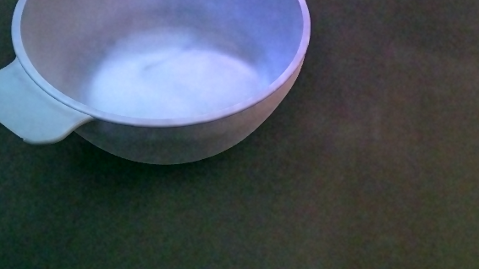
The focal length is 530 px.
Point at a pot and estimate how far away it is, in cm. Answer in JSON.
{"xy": [224, 9], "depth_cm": 28.8}
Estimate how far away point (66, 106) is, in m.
0.187
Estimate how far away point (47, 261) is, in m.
0.201
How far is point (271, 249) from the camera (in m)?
0.218
